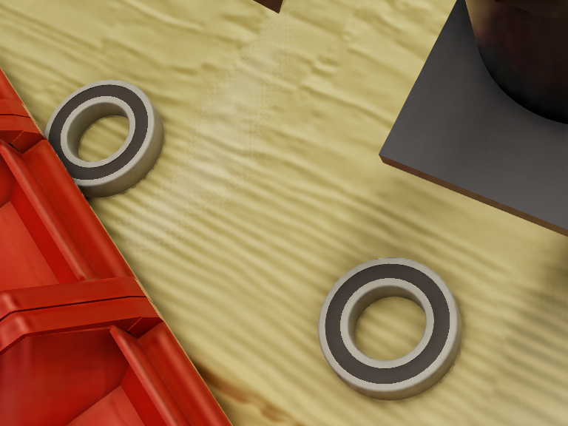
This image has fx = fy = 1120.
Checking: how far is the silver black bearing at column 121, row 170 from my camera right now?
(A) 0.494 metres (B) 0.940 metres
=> (A)
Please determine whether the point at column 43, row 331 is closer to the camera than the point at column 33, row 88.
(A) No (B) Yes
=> (B)
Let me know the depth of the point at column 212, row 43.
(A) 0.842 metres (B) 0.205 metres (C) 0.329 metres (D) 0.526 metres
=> (D)
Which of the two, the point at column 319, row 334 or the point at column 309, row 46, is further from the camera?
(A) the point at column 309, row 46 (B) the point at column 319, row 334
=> (A)
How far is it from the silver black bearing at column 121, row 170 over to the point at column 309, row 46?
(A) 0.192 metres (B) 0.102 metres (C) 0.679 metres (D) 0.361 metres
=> (B)
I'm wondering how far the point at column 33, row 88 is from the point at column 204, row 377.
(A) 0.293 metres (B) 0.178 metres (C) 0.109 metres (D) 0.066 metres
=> (B)
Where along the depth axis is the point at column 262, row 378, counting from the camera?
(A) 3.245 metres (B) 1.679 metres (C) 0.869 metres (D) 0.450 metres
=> (D)
